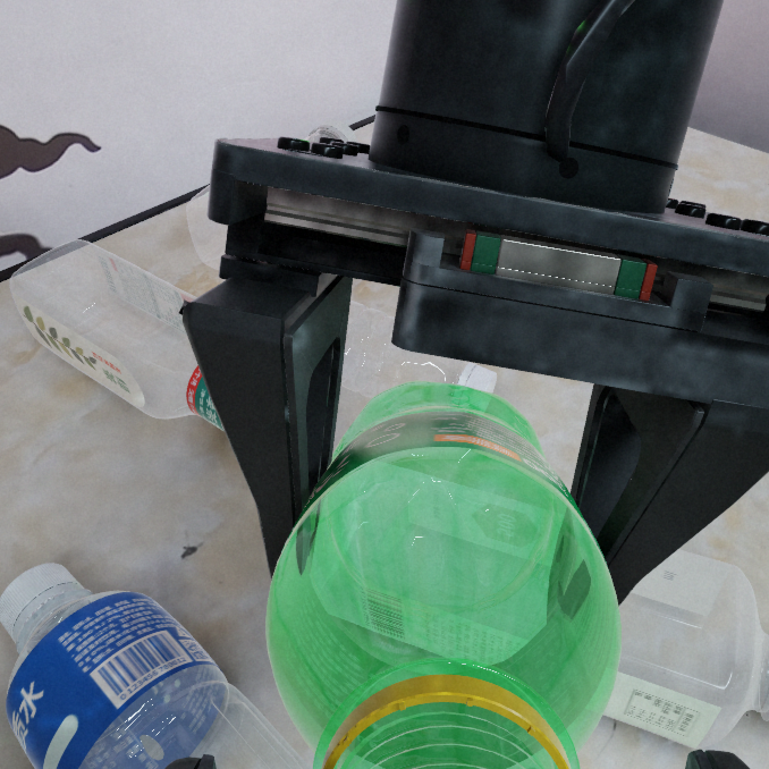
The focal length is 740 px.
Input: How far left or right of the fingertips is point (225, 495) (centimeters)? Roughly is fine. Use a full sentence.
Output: The lateral move that lines the hand up with point (225, 495) is 10cm left.
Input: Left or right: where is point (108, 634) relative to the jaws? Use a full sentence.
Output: Horizontally, point (108, 634) is offset from the gripper to the left.
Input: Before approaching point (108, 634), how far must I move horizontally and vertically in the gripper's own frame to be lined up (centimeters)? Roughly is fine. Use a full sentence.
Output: The sideways and vertical offset from the gripper's axis to point (108, 634) is 11cm left and 11cm down.
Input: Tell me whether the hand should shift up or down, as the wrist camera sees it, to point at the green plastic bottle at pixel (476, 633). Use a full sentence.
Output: Pointing the TCP at the green plastic bottle at pixel (476, 633) means moving it in the image up.
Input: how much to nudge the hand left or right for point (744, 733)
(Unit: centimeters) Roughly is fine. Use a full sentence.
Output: To line the gripper up with point (744, 733), it needs to move 12cm right.
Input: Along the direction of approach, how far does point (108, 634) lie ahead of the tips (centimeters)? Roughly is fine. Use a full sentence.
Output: Only counting the approach direction, point (108, 634) is forward of the fingertip plane by 14cm.
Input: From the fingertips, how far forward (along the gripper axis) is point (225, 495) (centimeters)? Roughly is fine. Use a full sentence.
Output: In the gripper's forward direction, the gap from the tips to point (225, 495) measures 26cm.
